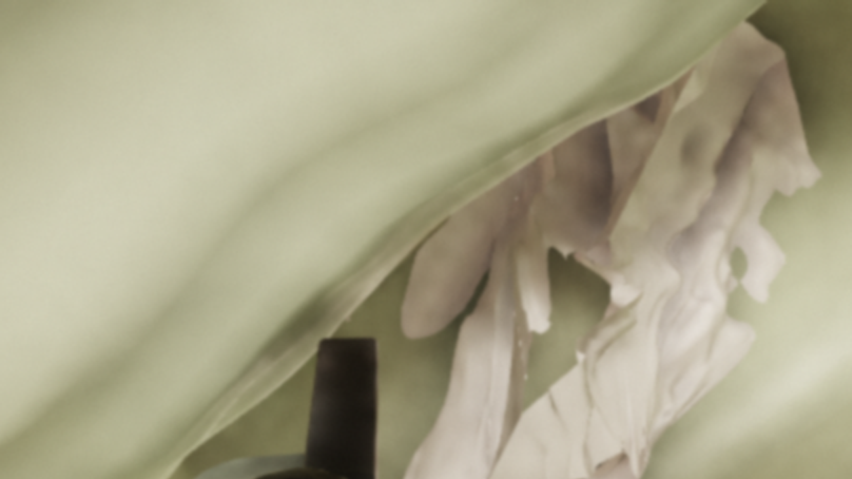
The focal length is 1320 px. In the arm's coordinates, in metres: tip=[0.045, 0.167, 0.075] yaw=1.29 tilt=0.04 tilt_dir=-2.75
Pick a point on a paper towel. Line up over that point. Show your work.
Paper towel: at (619, 198)
Going straight down, the gripper lands at: (557, 235)
Error right in the image: about 0.011 m
Error up in the image: about 0.005 m
Image right, in the arm's axes = (cos(yaw), sin(yaw)) = (cos(1.29), sin(1.29)) = (0.277, 0.961)
Image up, in the arm's axes = (-sin(yaw), cos(yaw)) = (-0.961, 0.277)
Move = error right * image right + error up * image up = 0.011 * (0.277, 0.961) + 0.005 * (-0.961, 0.277) = (-0.002, 0.012) m
Goal = tip + move = (0.045, 0.167) + (-0.002, 0.012) = (0.043, 0.179) m
Distance to move = sqrt((-0.002)^2 + 0.012^2) = 0.012 m
Lined up before moving (within 0.02 m)? 0.012 < 0.02, so yes
